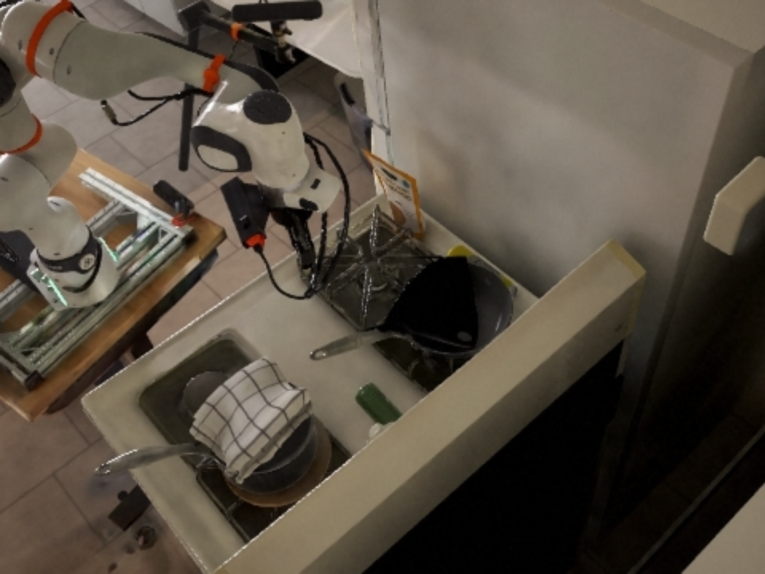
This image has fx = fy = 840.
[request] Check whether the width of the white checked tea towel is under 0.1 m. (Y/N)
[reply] N
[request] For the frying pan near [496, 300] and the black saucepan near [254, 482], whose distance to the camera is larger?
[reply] the frying pan
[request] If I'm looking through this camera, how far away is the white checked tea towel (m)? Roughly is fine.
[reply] 1.3 m
